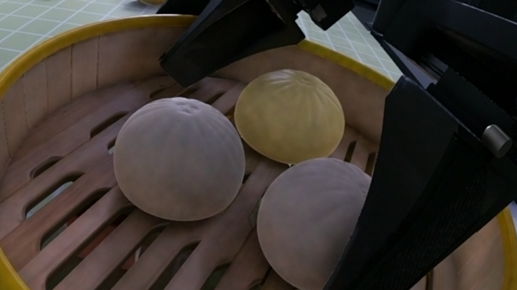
**Question:** How far into the scene is the white bun @ (x=188, y=137), counting from the camera in m?
**Answer:** 0.131

**Question:** Compared to 0.1 m, is the white bun @ (x=188, y=137) wider?
**Answer:** No.

**Question:** How far is the yellow bun @ (x=285, y=120) from me, looking through this camera in m?
**Answer:** 0.168

